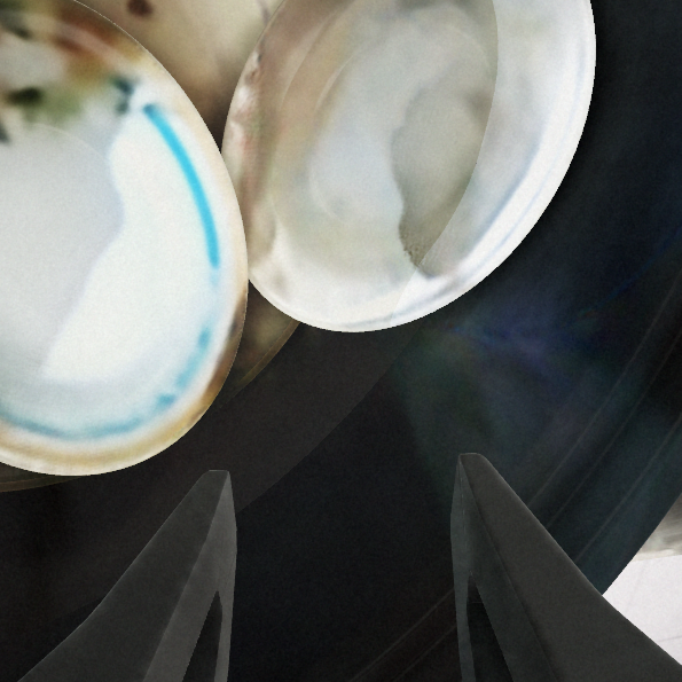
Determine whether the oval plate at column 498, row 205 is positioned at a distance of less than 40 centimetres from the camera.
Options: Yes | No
Yes
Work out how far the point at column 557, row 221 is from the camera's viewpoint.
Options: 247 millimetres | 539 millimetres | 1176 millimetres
247 millimetres
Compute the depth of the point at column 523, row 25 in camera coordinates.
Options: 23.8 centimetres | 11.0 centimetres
23.8 centimetres
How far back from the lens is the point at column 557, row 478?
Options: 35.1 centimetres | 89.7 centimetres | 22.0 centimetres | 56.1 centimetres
22.0 centimetres
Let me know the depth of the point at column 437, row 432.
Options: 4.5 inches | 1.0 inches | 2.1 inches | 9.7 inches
9.7 inches
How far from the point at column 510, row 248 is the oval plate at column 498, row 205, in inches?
0.5 inches.
